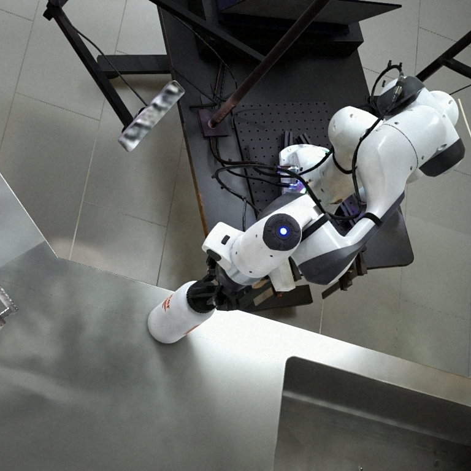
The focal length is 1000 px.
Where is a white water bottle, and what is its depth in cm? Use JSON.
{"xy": [179, 321], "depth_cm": 215.5}
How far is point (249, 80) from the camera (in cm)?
244.4
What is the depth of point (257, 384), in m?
2.348
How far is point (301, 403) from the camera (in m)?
2.650
